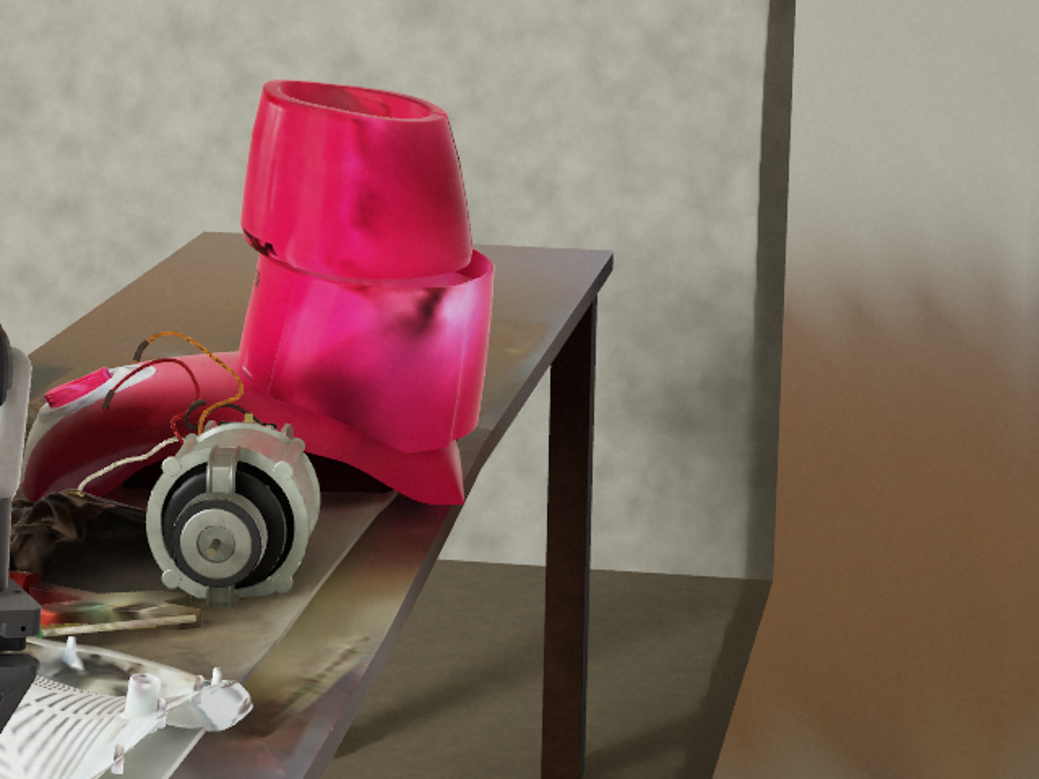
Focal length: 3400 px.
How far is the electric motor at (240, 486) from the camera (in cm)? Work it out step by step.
True size ≈ 12.4 cm
Endpoints: (200, 597), (264, 423)
Size in pixels = sqrt((264 - 200)^2 + (597 - 423)^2) = 185 px
Distance = focal length * true size / size in pixels = 3400 * 12.4 / 185 = 227.9 cm
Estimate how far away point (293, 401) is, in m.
2.33
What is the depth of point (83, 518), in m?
2.18
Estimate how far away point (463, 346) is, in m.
2.35
